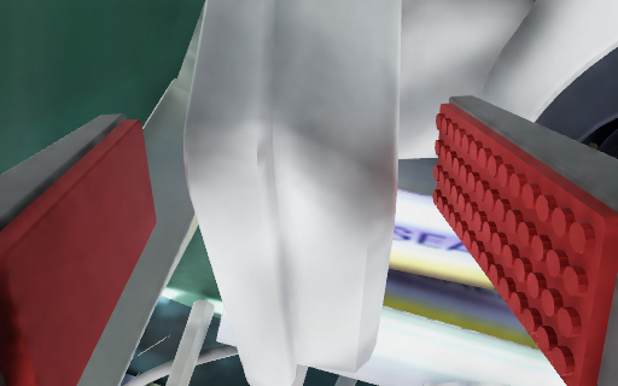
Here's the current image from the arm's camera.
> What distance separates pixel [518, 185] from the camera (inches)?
2.7 inches.
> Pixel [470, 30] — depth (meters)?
0.150 meters.
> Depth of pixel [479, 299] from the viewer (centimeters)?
29.2 centimeters.
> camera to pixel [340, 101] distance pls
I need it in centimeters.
10.6 centimeters.
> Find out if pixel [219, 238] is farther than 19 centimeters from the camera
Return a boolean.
False
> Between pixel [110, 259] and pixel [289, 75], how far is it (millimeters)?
47 millimeters.
